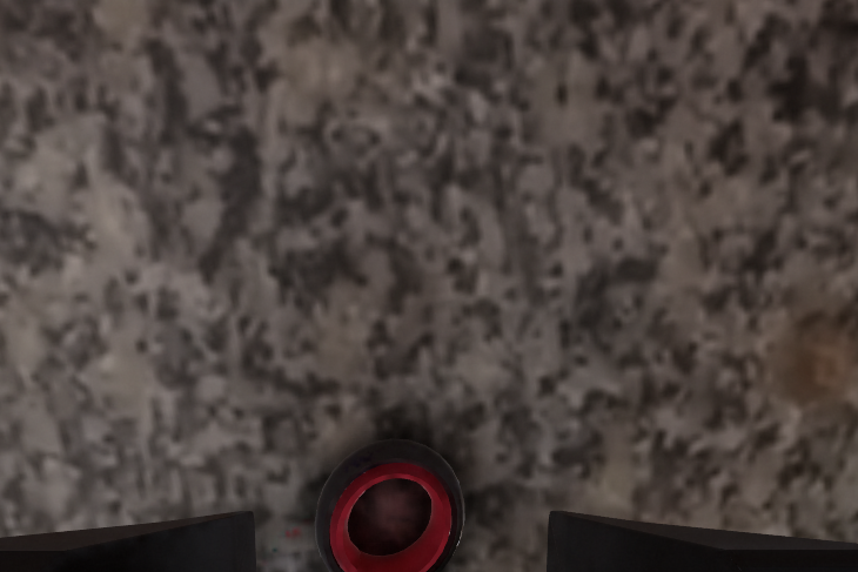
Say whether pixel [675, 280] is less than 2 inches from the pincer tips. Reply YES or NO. NO
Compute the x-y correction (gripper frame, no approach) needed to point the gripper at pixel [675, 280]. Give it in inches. 2.2 inches right, then 1.8 inches up
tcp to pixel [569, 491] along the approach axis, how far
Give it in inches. approx. 1.0 inches
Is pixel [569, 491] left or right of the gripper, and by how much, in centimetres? 3.6 centimetres right
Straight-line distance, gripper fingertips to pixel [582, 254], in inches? approx. 2.7 inches
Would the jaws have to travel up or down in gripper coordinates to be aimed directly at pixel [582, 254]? up
